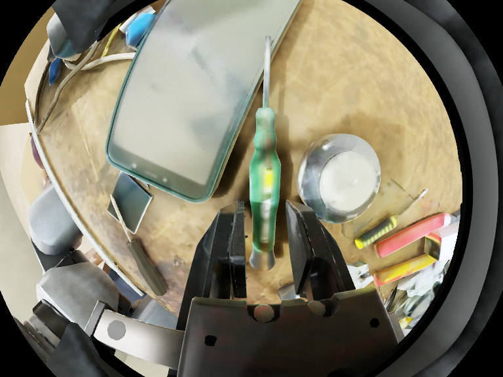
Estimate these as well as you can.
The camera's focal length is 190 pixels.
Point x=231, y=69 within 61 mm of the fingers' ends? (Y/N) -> N.
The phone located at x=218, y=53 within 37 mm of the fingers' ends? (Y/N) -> N.
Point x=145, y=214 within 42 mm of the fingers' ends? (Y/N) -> N.
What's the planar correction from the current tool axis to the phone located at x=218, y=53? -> Left: 24 mm, then up: 83 mm.
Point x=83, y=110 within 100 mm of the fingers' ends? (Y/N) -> N.
